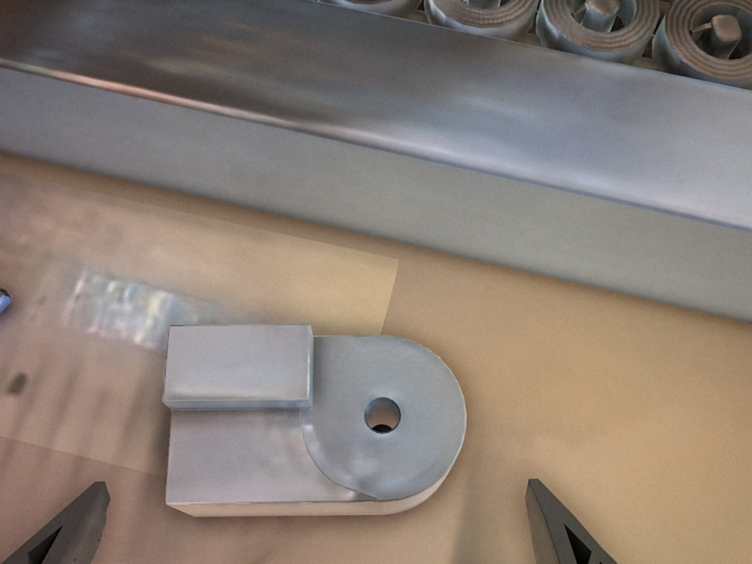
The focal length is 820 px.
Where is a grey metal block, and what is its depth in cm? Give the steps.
Location: (280, 443)
Edge pixels: (170, 421), (466, 417)
Apparent size = sqrt((466 - 170)**2 + (421 - 417)**2) = 296 px
True size ~ 4.6 cm
Depth = focal length * true size / apparent size = 820 * 4.6 / 296 = 12.7 cm
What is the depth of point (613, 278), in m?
0.152
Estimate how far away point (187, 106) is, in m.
0.132
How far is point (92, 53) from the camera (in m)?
0.135
